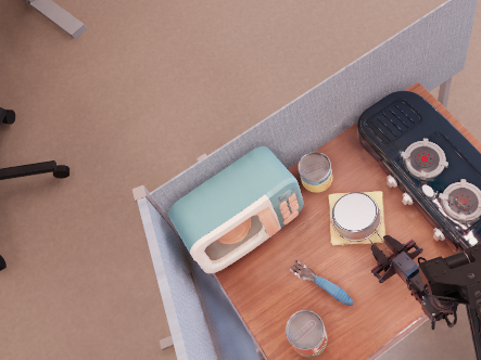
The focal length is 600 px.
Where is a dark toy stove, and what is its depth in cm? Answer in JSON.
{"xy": [408, 124], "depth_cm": 123.1}
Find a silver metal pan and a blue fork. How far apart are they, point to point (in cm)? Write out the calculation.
Silver metal pan: at (355, 217), depth: about 114.3 cm
Blue fork: at (303, 275), depth: about 114.2 cm
Gap in the image plane: about 14.9 cm
Depth gap = 114.3 - 114.2 = 0.1 cm
Straight-line distance = sqrt(gap in the image plane^2 + depth gap^2) = sqrt(14.9^2 + 0.1^2) = 14.9 cm
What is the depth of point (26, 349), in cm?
187.5
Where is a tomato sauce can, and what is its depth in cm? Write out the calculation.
Position in the image: (307, 326)
Edges: (287, 340), (324, 328)
Size in pixels = sqrt((324 - 287)^2 + (340 - 328)^2) = 39 px
Real size: about 6.5 cm
Depth = focal length * real size / size in pixels = 600 * 6.5 / 39 = 100.0 cm
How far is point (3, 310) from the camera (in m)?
1.948
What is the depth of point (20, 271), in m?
2.008
